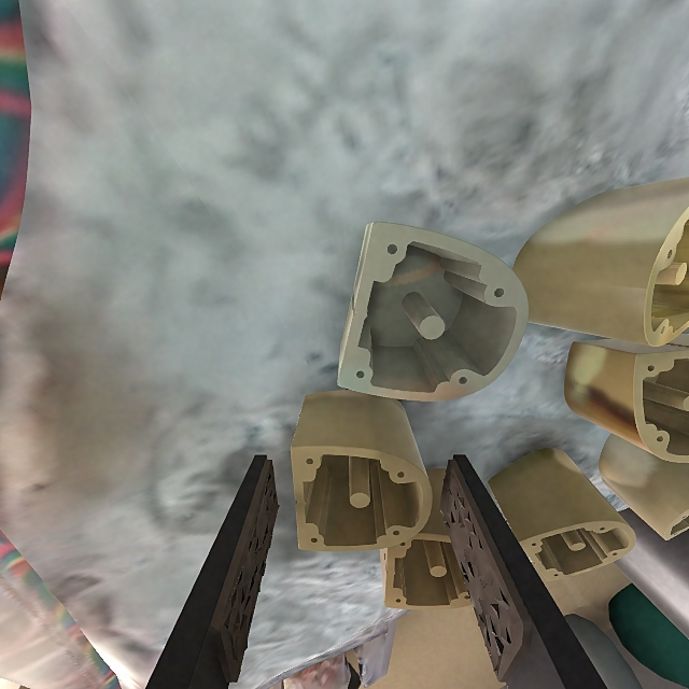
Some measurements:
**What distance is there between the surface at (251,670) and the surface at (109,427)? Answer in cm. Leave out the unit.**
18.5

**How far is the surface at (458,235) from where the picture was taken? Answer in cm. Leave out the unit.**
10.8

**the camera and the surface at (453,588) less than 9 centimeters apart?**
nope

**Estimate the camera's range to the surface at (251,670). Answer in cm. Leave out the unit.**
16.9

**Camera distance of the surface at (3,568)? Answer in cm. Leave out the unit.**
12.3

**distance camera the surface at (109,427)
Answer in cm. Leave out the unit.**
9.1

